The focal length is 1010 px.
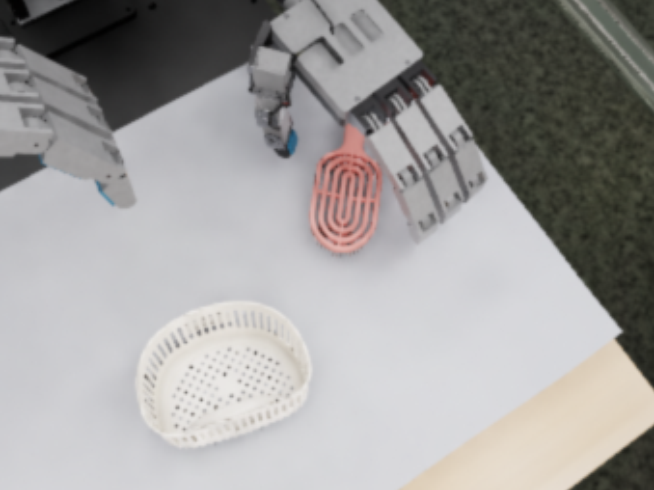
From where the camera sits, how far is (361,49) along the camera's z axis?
97.8 cm

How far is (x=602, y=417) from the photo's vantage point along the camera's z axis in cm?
107.3

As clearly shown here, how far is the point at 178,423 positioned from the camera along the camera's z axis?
41.09 inches

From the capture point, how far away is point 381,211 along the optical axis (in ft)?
3.717

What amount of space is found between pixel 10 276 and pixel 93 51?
1.774 ft

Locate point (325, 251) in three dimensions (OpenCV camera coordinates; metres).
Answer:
(0.000, 0.008, 1.115)

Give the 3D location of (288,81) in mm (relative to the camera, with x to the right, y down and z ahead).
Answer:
(-34, -154, 978)

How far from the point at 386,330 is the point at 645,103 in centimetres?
109.9

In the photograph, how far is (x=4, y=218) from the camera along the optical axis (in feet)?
3.685

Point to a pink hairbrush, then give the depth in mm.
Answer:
(357,149), 1129 mm

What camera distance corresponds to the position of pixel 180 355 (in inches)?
41.80

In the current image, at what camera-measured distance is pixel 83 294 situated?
1.095 meters

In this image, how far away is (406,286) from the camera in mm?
1102

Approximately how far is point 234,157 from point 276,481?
36.3 cm

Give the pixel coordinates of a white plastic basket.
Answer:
(182, 355)
